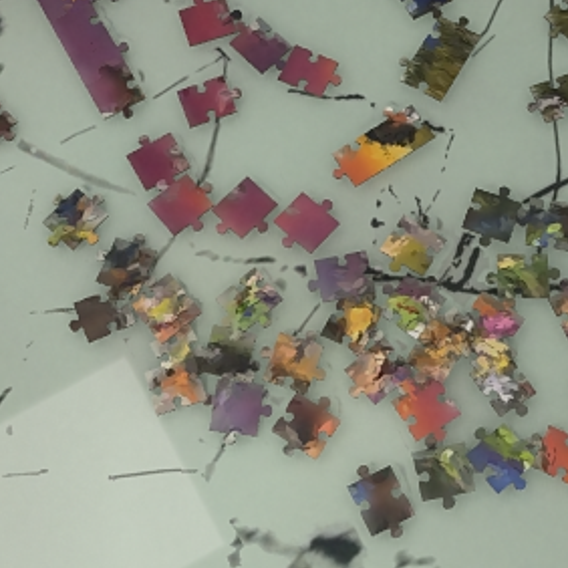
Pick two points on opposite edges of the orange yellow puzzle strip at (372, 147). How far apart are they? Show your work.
Actual span ≈ 7.1 cm
Opposite edges: (332, 175), (420, 116)
Apparent span = √((420 − 332)² + (175 − 116)²) = 106 px
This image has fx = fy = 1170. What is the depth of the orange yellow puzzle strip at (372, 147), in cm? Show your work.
Distance from the camera = focal length × actual span ÷ apparent span = 1170 × 7.1 ÷ 106 = 78.4 cm
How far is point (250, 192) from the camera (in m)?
0.75
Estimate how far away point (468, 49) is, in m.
0.78
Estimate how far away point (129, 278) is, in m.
0.73
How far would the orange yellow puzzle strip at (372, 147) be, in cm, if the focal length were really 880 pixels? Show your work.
Distance from the camera = focal length × actual span ÷ apparent span = 880 × 7.1 ÷ 106 = 58.9 cm
